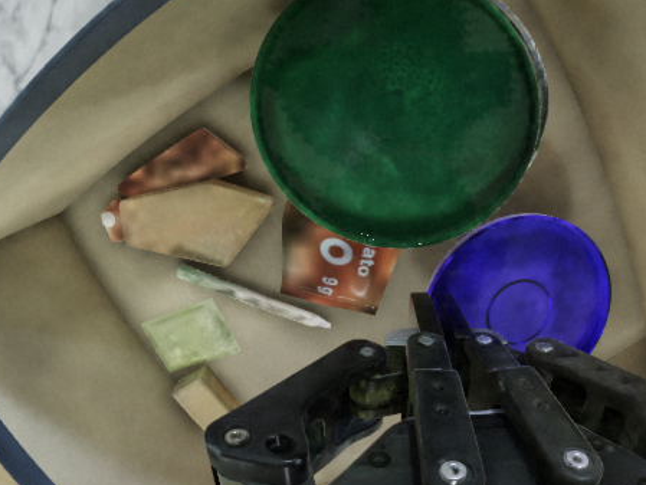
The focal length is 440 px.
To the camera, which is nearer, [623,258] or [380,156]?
[380,156]

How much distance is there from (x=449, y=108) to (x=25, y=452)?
0.665 feet

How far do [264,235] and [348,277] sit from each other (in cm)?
4.5

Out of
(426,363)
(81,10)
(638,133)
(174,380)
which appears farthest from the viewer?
(174,380)

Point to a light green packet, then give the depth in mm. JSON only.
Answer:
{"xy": [176, 347], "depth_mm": 226}

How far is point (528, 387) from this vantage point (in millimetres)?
93

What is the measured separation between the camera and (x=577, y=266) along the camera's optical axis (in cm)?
16.1

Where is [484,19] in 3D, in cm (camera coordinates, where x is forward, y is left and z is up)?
(10.8, -4.5, 6.5)

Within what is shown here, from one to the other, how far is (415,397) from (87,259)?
202 millimetres

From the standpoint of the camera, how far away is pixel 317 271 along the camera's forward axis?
20.7cm

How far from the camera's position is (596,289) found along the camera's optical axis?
0.537ft

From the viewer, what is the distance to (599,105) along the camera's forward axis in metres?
0.160

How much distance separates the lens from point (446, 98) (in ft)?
0.385

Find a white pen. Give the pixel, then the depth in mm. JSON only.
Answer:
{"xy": [217, 287], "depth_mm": 210}

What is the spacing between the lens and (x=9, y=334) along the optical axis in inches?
6.08

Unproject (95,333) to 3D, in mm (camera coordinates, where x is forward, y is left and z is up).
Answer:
(205, 120, -46)

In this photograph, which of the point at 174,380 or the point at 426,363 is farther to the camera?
the point at 174,380

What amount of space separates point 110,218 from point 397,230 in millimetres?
149

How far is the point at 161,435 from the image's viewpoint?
0.211m
